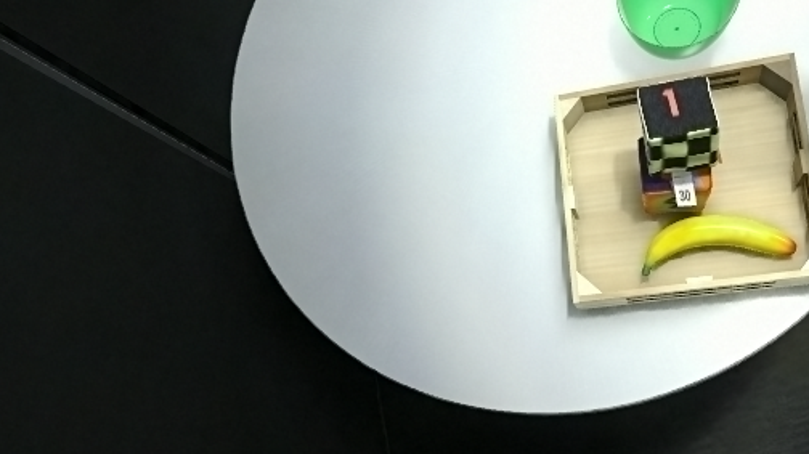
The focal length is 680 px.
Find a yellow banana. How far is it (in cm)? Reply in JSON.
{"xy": [769, 243], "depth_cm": 81.1}
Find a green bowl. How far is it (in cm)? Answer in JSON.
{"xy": [662, 15], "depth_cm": 93.3}
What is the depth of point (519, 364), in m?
0.888
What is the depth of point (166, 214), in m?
1.072
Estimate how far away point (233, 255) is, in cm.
122.8
